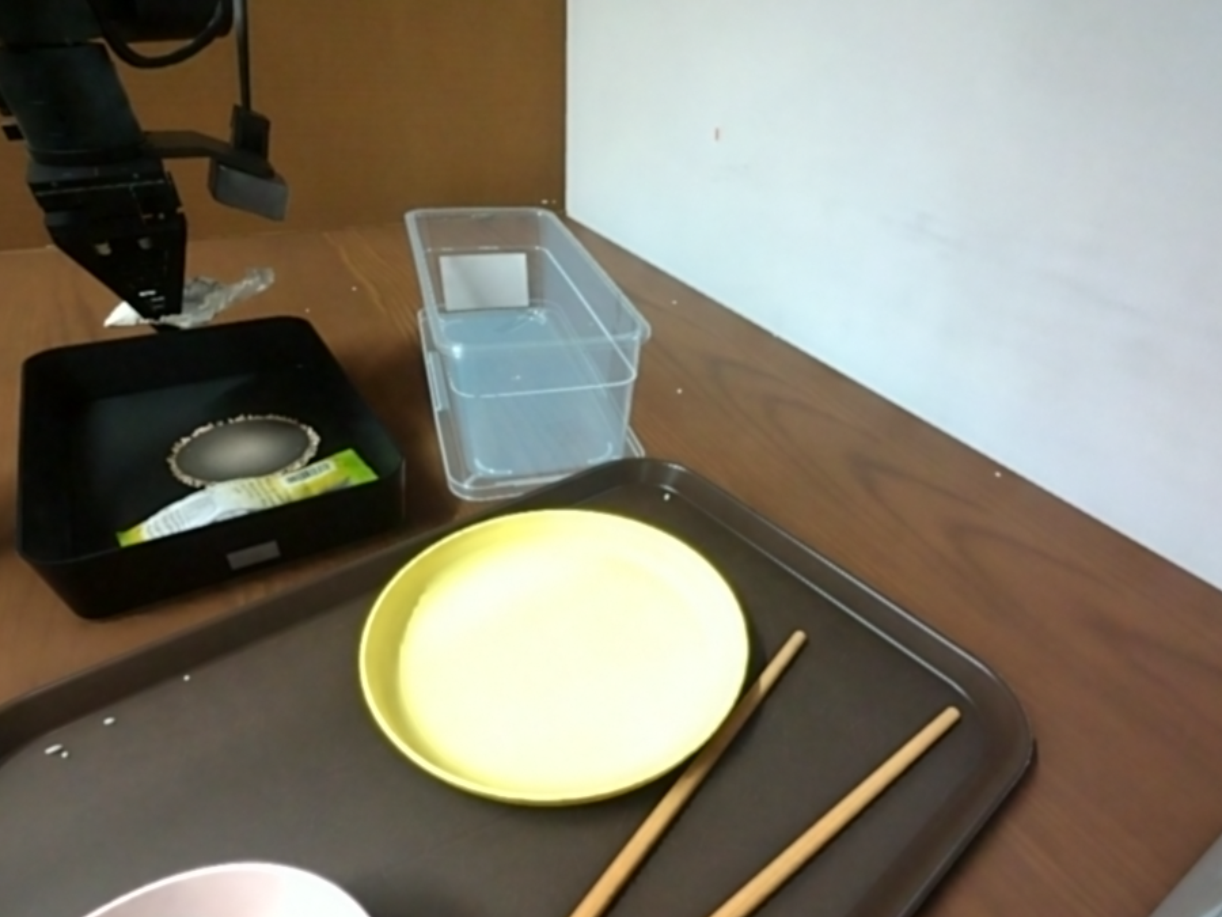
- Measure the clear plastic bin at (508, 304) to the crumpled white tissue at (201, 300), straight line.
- approx 11.3 in
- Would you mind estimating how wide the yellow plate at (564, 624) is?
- 7.3 in or so.
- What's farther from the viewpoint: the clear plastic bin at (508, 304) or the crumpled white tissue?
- The clear plastic bin is further.
